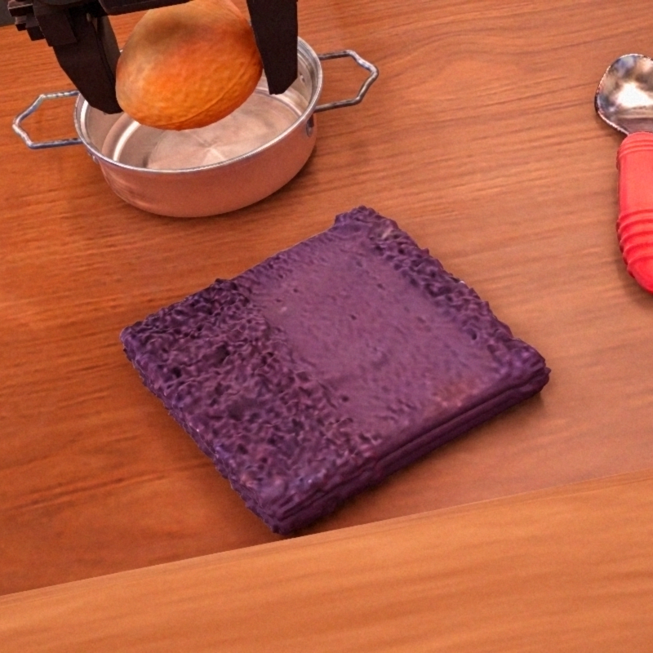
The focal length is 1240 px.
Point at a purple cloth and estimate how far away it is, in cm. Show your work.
Location: (324, 421)
Endpoints: (193, 439), (465, 283)
Apparent size = sqrt((465 - 193)**2 + (439 - 283)**2) = 314 px
Physical size ~ 10.5 cm
Depth = focal length * physical size / apparent size = 1240 * 10.5 / 314 = 41.5 cm
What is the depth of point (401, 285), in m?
0.42
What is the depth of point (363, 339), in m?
0.41
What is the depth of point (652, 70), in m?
0.50
